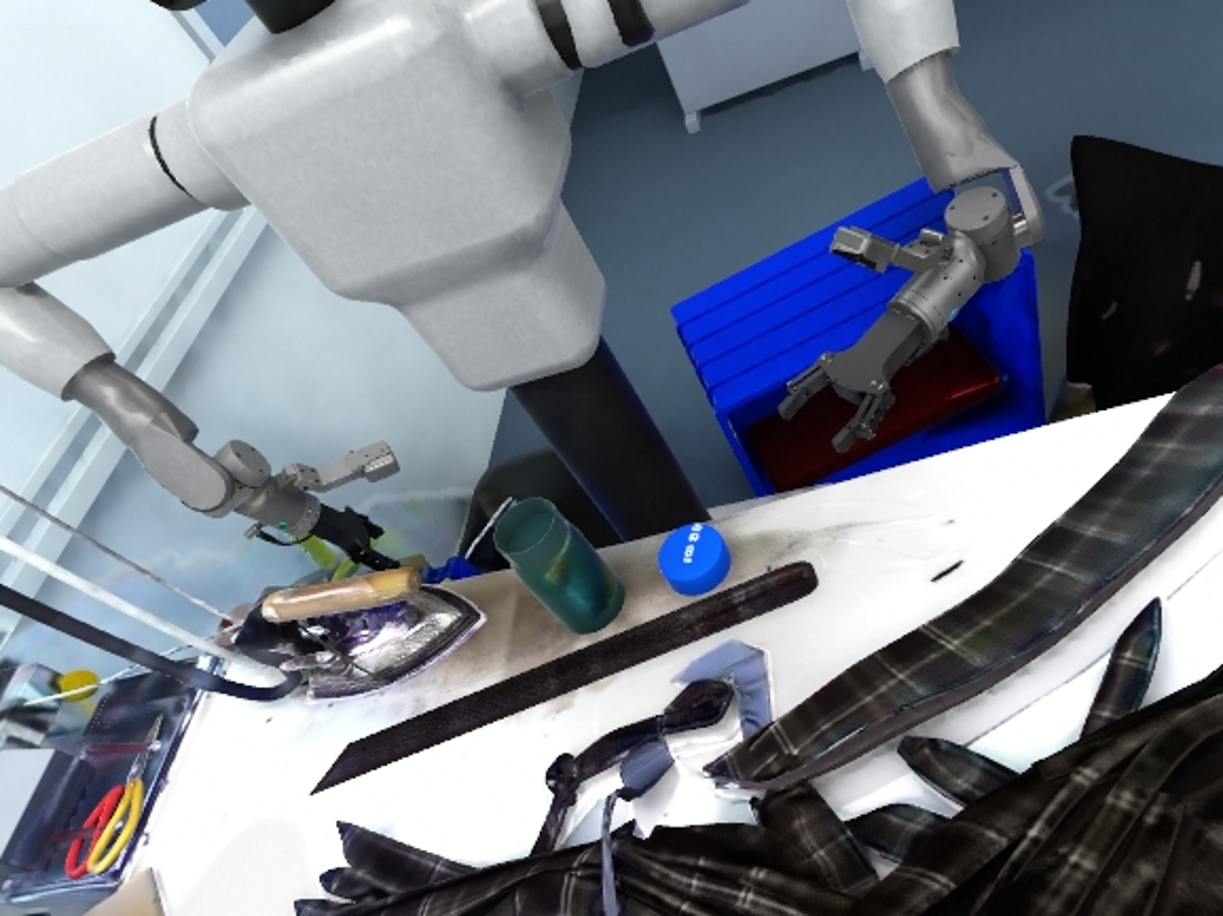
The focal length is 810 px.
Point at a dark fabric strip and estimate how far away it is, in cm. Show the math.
Pixel: (633, 648)
Endpoints: (328, 769), (815, 573)
Apparent span = √((815 - 328)² + (769 - 573)²) = 525 px
True span ≈ 55.9 cm
Depth = focal length × true span / apparent span = 810 × 55.9 / 525 = 86.2 cm
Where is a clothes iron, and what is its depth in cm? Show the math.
Pixel: (367, 625)
Endpoints: (241, 653), (484, 620)
Apparent span = √((484 - 241)² + (653 - 620)²) = 245 px
True span ≈ 27.2 cm
Depth = focal length × true span / apparent span = 810 × 27.2 / 245 = 89.9 cm
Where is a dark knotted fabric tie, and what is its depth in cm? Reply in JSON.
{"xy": [712, 701], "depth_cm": 73.8}
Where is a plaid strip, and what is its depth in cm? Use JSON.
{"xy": [1213, 419], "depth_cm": 70.8}
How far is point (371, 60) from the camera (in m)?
0.616
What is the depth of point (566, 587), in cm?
79.5
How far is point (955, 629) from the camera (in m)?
0.671
